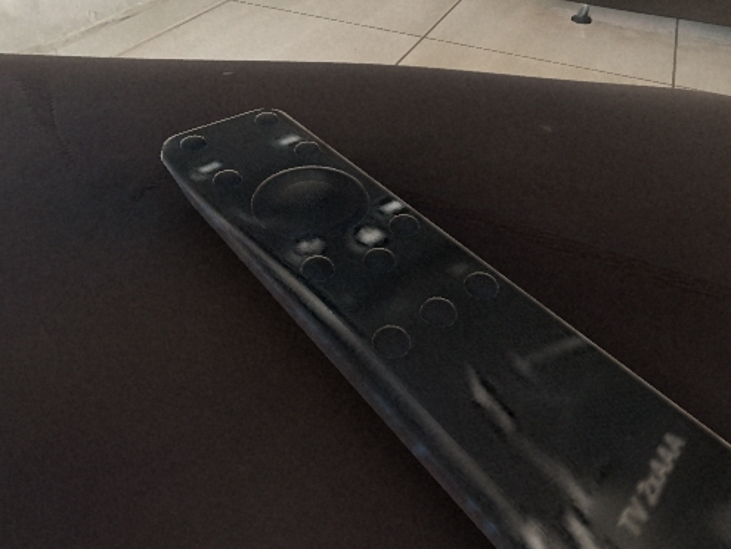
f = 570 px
- Does the camera see the black remote at (491,413) at a greater distance than the surface at (12,160)?
- No.
- depth from camera for the surface at (293,145)
A rough figure will do.
- 13 cm.
- Depth of the surface at (201,496) from the viewer? A rough figure will do.
- 10 cm.
- Compared to the surface at (19,332), how much farther from the lens is the surface at (170,3)? A rough figure will do.
- 129 cm.
- Between the surface at (387,261) and the black remote at (491,413), how far is it? A rough figure will do.
- 3 cm.
- distance camera the surface at (520,130)
A rough figure will do.
- 19 cm.
- the camera and the surface at (387,261) more than 30 cm apart?
- No.
